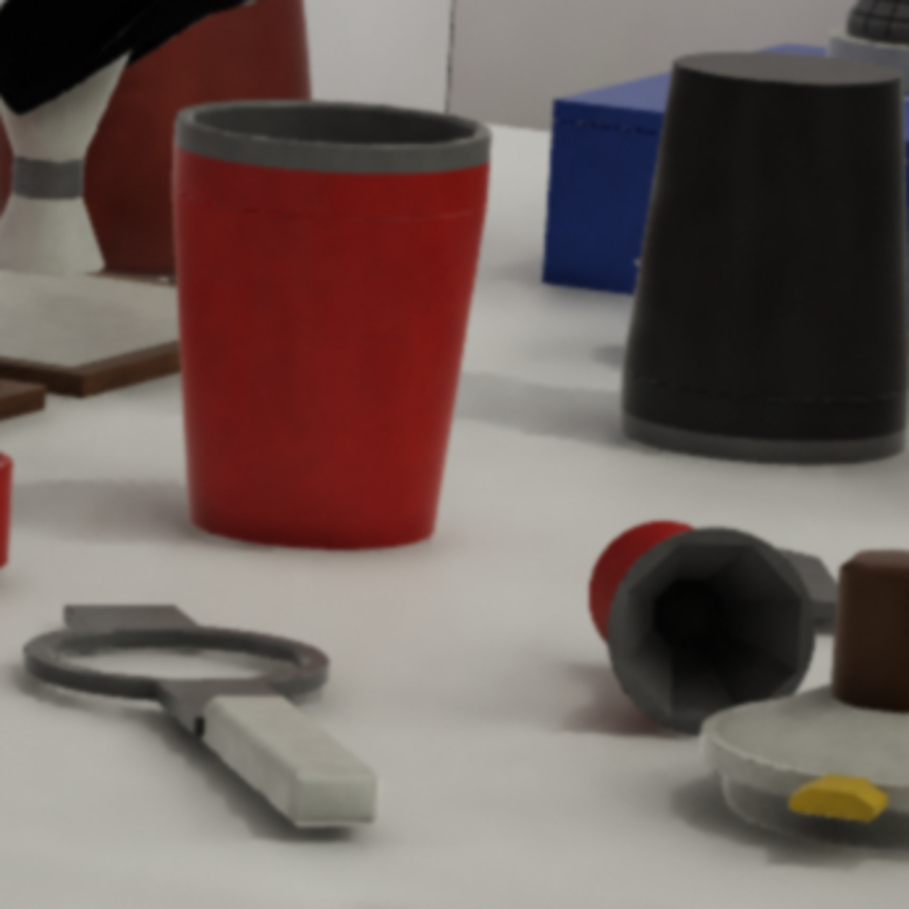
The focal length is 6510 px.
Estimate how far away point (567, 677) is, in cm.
133.7
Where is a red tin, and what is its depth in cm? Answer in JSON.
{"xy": [349, 234], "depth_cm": 142.7}
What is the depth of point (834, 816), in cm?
119.1
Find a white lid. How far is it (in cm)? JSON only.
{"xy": [836, 781], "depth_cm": 119.7}
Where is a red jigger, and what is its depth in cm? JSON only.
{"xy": [750, 637], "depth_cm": 130.5}
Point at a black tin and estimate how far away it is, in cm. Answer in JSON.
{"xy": [755, 234], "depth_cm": 156.7}
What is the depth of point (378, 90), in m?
2.134
